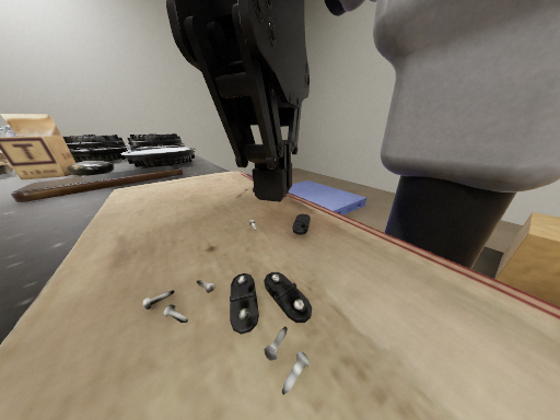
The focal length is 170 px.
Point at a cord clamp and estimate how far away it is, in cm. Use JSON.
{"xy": [241, 302], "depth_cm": 6.0}
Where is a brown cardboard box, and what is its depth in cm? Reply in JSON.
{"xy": [41, 161], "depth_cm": 28.0}
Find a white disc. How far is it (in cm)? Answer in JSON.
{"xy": [141, 156], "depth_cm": 32.1}
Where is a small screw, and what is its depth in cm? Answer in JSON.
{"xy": [288, 384], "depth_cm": 4.1}
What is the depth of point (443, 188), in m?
0.222
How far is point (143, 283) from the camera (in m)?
0.072
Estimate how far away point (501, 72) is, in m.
0.156
